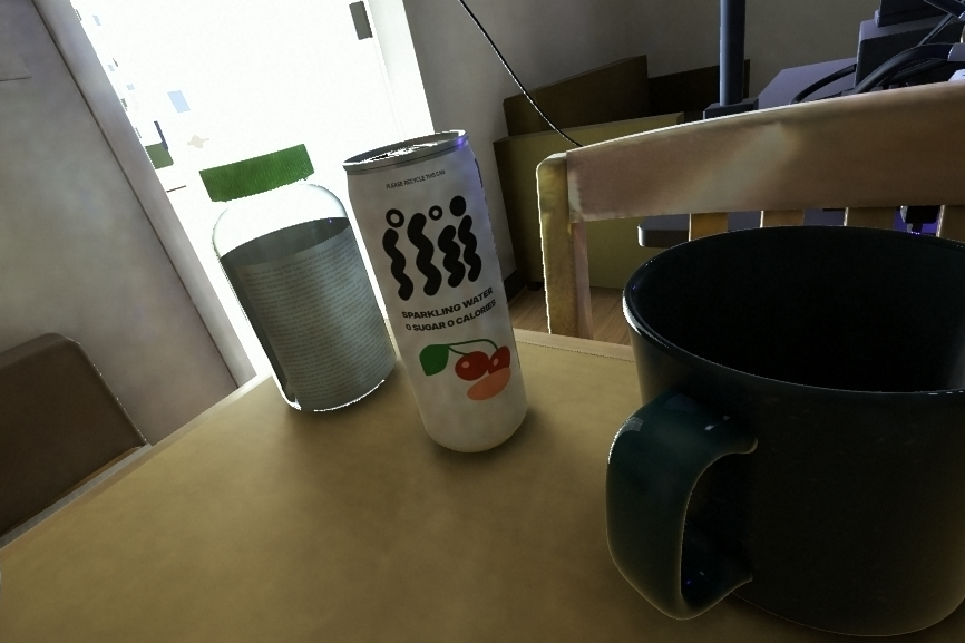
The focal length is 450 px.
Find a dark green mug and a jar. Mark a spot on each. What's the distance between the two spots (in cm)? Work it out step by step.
Dark green mug: pixel (880, 498), depth ≈ 10.6 cm
Jar: pixel (306, 339), depth ≈ 25.9 cm
Offset across the image ≈ 19.0 cm
Depth offset = 25.9 - 10.6 = 15.3 cm
Total distance = sqrt(offset across the image^2 + depth offset^2) = sqrt(19.0^2 + 15.3^2) = 24.4 cm
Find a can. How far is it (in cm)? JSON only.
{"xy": [438, 183], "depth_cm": 16.9}
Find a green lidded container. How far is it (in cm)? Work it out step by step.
Location: (265, 178)
Opposite edges: (205, 187), (310, 158)
Size in the image = sqrt((310 - 205)^2 + (187 - 158)^2) = 109 px
Physical size ≈ 5.7 cm
Distance from the camera = focal length * physical size / size in the image = 450 * 5.7 / 109 = 23.5 cm
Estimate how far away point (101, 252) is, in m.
0.876
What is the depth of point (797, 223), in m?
0.304
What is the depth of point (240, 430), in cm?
29.0
